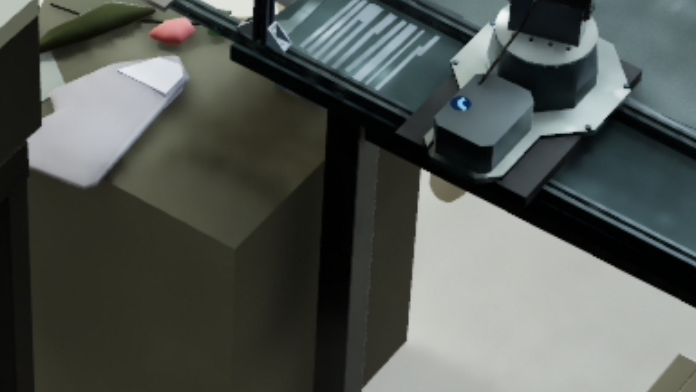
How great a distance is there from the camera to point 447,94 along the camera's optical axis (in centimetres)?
405.7

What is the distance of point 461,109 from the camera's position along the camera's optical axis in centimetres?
396.4

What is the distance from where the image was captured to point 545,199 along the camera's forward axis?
156.87 inches

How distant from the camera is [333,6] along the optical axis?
4.21m

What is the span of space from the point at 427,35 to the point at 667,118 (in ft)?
1.05

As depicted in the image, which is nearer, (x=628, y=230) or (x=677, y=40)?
(x=628, y=230)

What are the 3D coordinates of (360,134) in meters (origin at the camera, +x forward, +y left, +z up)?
(4.156, -0.016, 0.076)

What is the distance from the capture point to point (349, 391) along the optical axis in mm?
4518

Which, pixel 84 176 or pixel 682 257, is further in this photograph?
pixel 84 176

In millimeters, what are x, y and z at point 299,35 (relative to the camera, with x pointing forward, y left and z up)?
(4171, 60, 199)

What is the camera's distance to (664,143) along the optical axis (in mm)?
4061

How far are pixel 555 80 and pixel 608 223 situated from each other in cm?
18.8

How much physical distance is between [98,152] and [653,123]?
0.71m

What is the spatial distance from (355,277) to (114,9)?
1.566ft

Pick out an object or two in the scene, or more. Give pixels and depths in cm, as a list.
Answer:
- pink toy [165,33]: 440.8 cm

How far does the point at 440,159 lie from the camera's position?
3.97m

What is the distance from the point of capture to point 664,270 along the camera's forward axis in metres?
3.93
